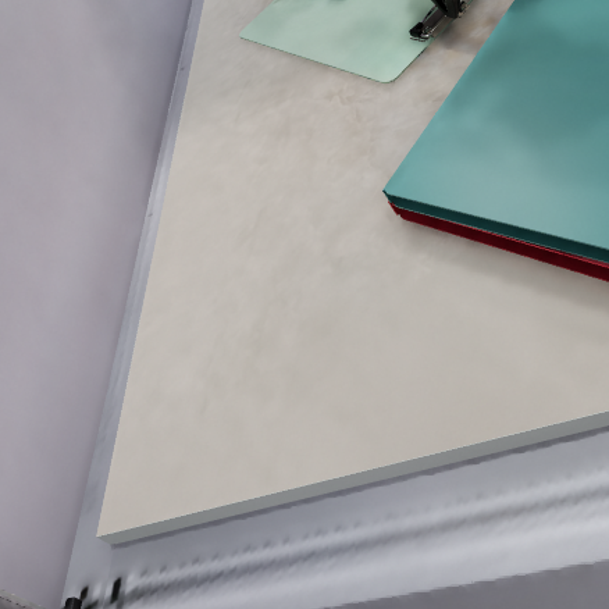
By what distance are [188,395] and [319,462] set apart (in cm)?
13.7

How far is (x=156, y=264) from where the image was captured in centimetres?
69.0

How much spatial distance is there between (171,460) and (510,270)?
0.277m

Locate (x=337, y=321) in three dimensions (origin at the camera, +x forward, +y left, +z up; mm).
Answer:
(538, -24, -9)

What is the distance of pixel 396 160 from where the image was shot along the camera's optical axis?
23.58 inches

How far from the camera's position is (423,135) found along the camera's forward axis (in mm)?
542

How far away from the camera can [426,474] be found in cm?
46.1

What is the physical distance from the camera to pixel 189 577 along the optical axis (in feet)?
1.669

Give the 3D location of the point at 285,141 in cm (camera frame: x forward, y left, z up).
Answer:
(69.6, 1.9, 16.5)

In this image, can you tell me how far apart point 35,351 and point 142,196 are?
255 millimetres

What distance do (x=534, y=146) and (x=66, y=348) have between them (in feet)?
1.347

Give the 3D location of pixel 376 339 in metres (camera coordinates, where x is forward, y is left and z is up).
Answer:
(0.512, -0.050, -0.021)

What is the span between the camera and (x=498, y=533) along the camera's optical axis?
424mm

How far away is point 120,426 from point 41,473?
0.066 m

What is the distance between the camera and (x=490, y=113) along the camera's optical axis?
0.519m

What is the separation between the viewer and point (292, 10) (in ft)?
2.751

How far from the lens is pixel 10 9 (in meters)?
0.658
